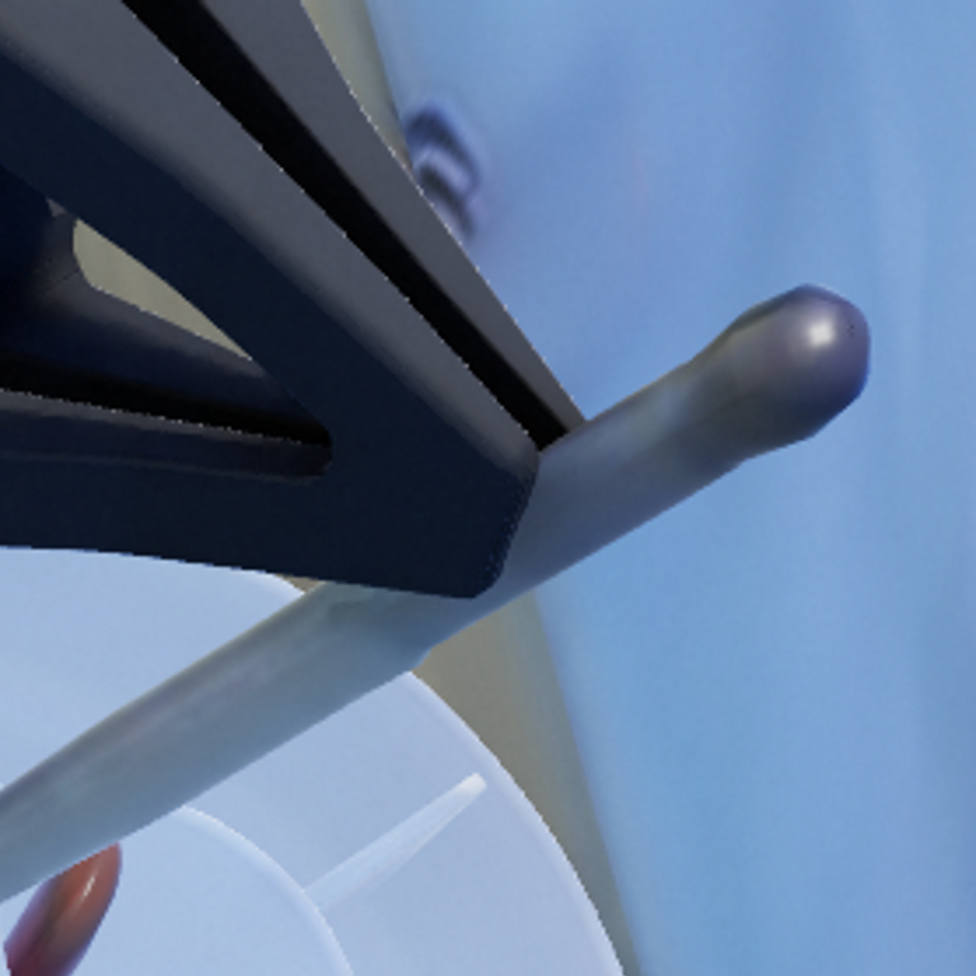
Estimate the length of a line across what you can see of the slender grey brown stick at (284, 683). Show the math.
True size ≈ 1.0 cm
Edges: (248, 626), (312, 727)
Size in the image = √((312 − 248)² + (727 − 626)²) = 120 px
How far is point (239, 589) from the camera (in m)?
0.447
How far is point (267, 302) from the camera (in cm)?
31.2
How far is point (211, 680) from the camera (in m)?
0.344
